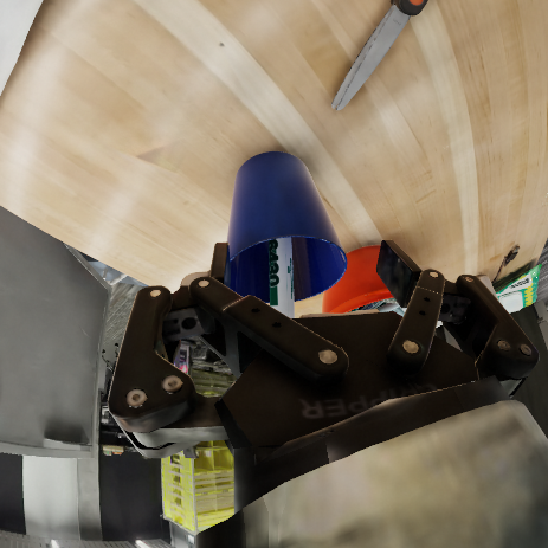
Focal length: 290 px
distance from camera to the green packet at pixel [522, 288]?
18.9 in
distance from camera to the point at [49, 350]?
41.6 in
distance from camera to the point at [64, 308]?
48.5 in
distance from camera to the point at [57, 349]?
44.2 in
